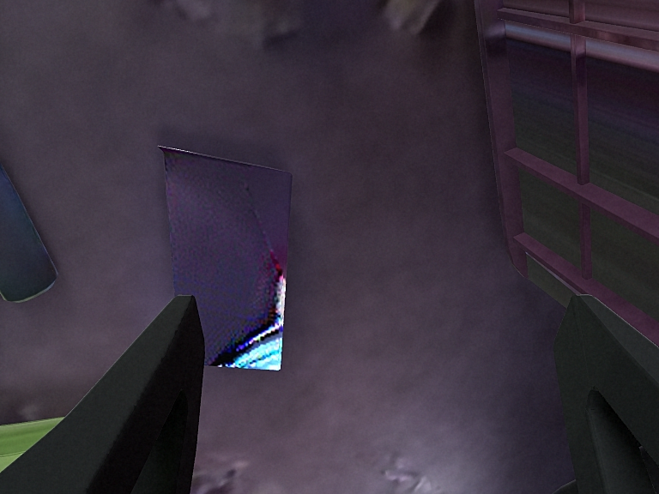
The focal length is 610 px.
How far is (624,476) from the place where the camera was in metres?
0.09

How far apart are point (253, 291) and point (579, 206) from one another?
0.13 m

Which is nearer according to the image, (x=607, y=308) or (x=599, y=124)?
(x=607, y=308)

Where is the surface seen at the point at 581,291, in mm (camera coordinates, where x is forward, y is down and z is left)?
(238, 17, -98)

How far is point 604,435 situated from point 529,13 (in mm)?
166

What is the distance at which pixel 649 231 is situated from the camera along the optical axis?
0.615ft

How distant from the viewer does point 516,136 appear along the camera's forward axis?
0.26 meters

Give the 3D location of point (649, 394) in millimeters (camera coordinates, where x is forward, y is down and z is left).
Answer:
(77, 18, -40)

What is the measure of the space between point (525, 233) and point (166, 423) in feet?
0.72

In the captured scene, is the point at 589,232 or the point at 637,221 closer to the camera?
the point at 637,221

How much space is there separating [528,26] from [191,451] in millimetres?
189

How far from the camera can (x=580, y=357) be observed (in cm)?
9.7

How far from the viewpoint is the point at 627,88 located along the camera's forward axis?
185 mm

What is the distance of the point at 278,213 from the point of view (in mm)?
243

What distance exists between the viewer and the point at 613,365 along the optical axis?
0.280 feet

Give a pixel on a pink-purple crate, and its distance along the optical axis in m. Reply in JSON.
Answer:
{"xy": [494, 63], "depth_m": 0.238}

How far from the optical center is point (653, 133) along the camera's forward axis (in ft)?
0.60

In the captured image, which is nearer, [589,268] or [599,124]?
[599,124]

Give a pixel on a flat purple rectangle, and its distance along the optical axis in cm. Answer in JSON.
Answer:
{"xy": [232, 281], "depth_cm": 25.1}
